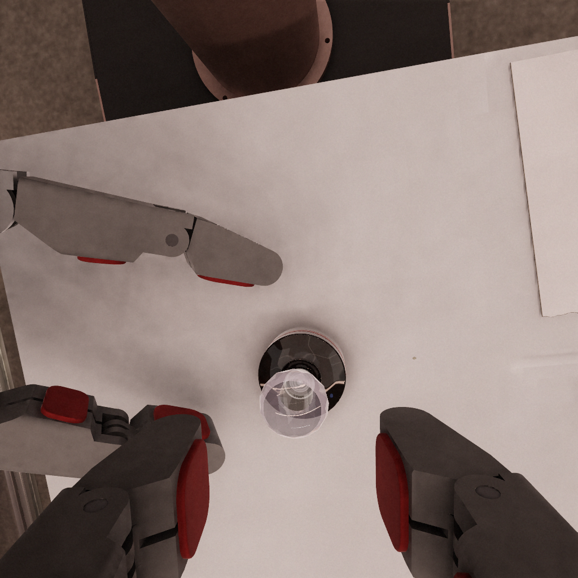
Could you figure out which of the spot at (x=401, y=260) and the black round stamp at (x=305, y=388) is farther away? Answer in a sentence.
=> The spot at (x=401, y=260) sits farther back.
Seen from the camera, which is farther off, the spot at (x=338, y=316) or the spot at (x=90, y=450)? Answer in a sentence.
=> I'd go with the spot at (x=338, y=316).
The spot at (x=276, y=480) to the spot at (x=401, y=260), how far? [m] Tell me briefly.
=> Somewhere around 0.17 m.
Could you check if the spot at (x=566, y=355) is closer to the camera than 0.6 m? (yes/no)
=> yes
